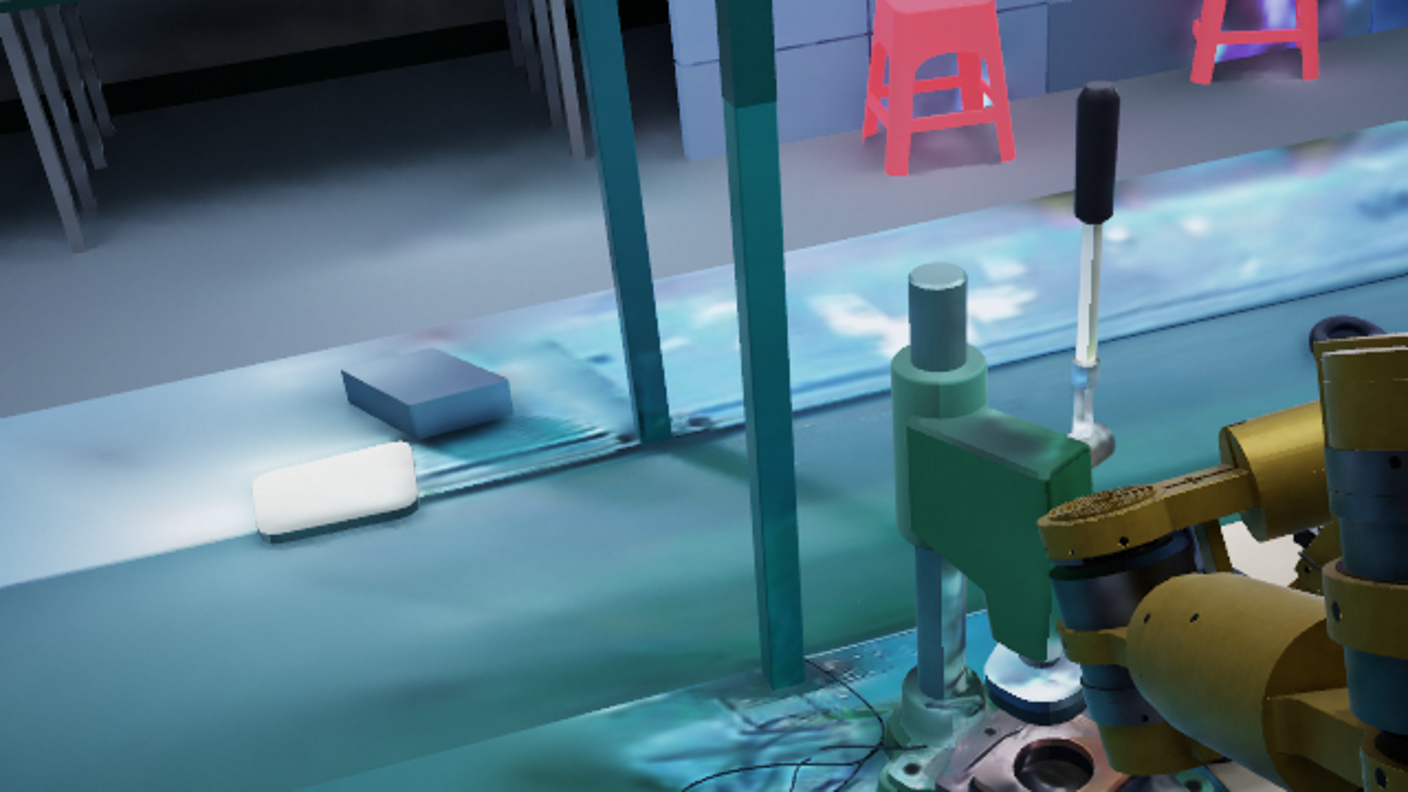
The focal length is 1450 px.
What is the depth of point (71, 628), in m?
1.374
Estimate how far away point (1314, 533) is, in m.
0.995
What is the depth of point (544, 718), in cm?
120.2
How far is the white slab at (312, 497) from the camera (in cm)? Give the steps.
True size ≈ 16.5 cm
Endpoints: (255, 510), (415, 476)
Size in the image = √((415 - 255)² + (510 - 476)²) = 164 px
Distance = focal length × true size / size in the image = 1450 × 16.5 / 164 = 145.9 cm
